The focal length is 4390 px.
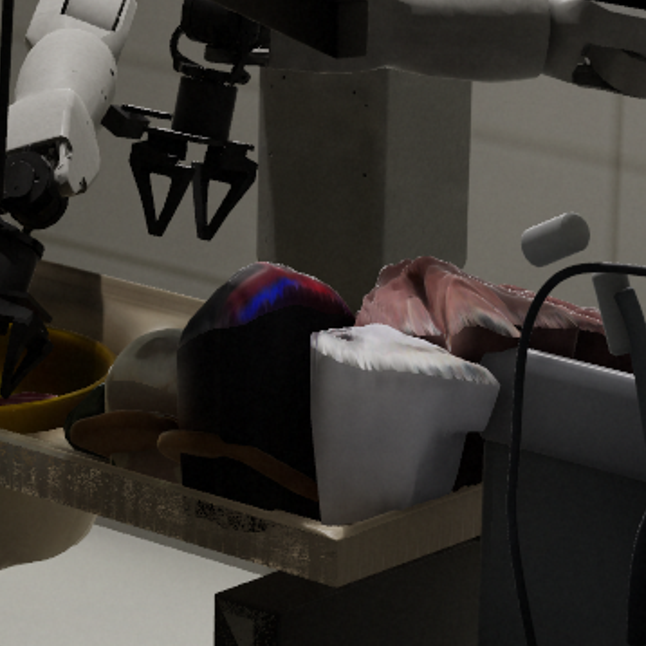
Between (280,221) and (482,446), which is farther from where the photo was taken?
(280,221)

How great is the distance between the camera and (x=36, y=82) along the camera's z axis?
182.30 inches

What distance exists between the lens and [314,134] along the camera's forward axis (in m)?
4.791

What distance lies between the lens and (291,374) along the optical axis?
3.979m

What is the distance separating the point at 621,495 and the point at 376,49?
2.071 ft

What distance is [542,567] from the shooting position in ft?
12.844

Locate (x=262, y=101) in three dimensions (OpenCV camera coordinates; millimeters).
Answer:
(-66, -243, 4832)

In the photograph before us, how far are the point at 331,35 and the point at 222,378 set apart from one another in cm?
35.9

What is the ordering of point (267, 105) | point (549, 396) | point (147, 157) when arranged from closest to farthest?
1. point (549, 396)
2. point (147, 157)
3. point (267, 105)

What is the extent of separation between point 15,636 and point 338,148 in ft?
5.385

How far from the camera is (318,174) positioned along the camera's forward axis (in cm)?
479.8

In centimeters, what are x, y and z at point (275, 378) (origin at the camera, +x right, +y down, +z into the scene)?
(-4.3, 5.0, 395.7)

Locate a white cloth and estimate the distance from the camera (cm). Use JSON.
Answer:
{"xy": [385, 414], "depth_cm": 390.0}

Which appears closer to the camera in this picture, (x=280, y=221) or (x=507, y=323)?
(x=507, y=323)

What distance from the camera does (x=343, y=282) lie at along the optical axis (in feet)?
15.764

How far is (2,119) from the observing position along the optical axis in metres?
4.084

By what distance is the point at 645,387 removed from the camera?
364.2cm

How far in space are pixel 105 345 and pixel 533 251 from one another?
0.988m
